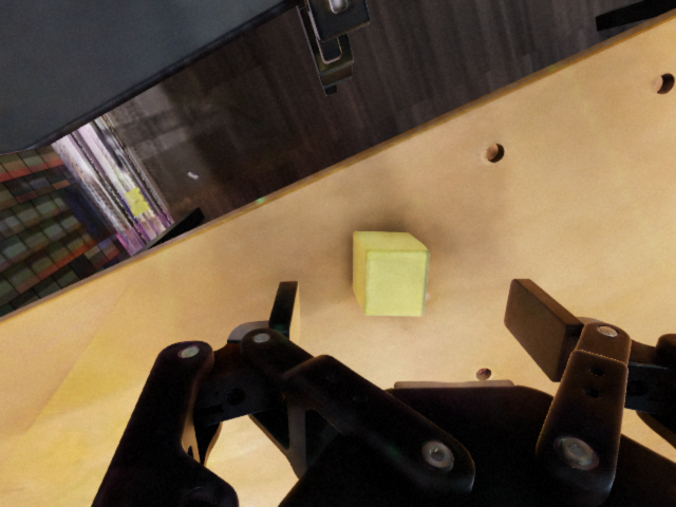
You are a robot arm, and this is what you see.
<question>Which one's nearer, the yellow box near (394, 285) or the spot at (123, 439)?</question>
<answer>spot at (123, 439)</answer>
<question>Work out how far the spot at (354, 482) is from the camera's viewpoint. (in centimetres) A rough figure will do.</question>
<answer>7</answer>
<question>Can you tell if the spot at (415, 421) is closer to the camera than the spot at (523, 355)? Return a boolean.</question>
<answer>True</answer>
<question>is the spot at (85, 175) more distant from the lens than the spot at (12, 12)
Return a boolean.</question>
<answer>True</answer>
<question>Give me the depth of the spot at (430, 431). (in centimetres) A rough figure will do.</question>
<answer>7</answer>
